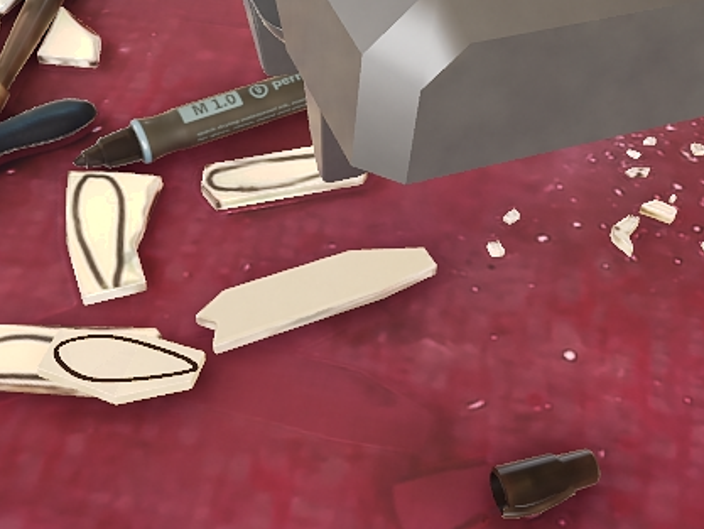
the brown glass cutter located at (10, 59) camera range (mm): 400
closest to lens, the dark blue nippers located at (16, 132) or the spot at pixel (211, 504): spot at pixel (211, 504)
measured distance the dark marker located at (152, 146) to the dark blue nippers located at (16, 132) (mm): 48
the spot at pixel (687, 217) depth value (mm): 362
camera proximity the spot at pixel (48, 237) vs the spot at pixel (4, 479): spot at pixel (4, 479)
